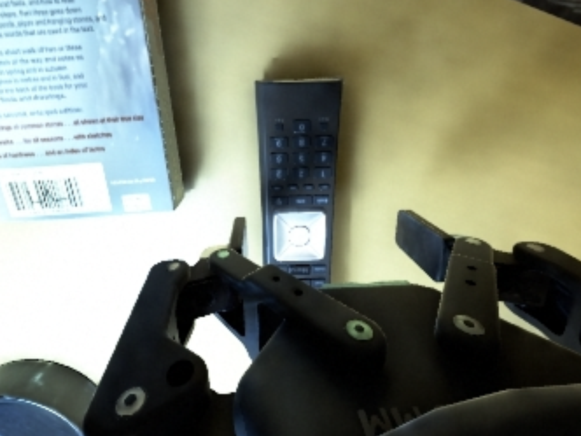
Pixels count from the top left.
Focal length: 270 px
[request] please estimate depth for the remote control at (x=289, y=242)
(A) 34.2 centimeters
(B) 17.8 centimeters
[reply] (B)
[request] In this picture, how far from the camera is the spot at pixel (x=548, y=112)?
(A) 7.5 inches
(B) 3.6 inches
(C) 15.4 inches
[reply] (A)
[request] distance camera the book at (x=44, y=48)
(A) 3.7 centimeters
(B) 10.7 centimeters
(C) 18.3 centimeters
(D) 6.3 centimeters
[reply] (B)
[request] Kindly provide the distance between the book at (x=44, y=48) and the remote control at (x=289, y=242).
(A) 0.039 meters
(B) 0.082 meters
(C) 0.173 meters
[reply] (C)
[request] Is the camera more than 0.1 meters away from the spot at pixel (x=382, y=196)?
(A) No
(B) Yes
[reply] (B)
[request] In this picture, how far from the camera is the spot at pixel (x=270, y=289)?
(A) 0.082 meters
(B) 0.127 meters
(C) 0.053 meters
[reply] (A)
